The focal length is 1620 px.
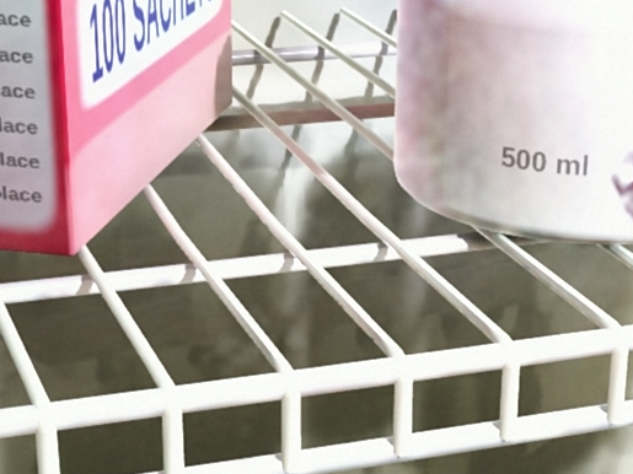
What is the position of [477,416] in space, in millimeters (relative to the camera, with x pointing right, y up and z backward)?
(77, -86, -768)

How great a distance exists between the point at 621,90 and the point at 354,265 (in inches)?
13.21

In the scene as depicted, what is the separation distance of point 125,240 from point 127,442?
0.094 metres

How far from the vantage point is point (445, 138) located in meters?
0.418

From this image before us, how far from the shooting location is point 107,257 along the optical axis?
682mm

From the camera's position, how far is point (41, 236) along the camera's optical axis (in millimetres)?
399

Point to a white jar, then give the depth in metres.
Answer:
(504, 136), 0.405 metres

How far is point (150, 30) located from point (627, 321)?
0.397 meters

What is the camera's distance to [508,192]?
1.342 ft

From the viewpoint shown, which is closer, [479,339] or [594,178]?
[594,178]

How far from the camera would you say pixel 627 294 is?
771mm

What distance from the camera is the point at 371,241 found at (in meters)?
0.719

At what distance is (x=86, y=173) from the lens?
0.404m

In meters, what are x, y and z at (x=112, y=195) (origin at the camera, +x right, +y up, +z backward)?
(-0.053, 0.011, -0.424)

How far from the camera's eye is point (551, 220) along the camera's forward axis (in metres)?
0.407

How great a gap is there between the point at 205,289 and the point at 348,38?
123mm
